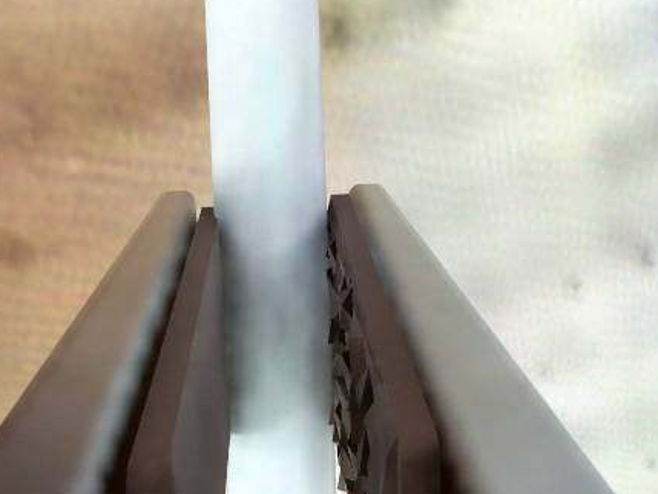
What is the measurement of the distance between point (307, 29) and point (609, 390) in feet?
0.475

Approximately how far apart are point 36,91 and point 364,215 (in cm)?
10.5

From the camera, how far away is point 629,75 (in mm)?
161

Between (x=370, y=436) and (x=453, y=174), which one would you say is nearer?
(x=370, y=436)

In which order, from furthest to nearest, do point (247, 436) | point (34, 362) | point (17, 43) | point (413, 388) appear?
point (34, 362)
point (17, 43)
point (247, 436)
point (413, 388)

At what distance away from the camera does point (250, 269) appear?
0.248ft

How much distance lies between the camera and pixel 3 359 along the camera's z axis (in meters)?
0.172

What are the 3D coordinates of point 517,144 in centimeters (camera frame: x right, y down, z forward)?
(4.0, -2.1, 16.4)

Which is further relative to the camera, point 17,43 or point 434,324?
point 17,43

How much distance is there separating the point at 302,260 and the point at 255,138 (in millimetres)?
13

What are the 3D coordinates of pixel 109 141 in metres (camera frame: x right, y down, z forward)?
(-0.045, -0.022, 0.157)

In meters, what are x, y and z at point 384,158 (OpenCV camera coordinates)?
(0.012, -0.019, 0.163)

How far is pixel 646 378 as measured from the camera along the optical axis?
7.31 inches

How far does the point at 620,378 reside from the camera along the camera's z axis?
0.185 metres

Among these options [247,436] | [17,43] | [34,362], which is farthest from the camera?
[34,362]

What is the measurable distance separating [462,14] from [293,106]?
94 millimetres

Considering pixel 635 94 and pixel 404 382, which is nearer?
pixel 404 382

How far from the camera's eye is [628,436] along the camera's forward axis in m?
0.191

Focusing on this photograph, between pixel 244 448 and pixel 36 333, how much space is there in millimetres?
104

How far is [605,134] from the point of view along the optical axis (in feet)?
0.540

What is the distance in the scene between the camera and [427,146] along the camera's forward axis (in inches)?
6.40

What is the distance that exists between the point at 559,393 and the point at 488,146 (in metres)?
0.064

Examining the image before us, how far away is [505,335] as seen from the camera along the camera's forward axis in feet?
0.588
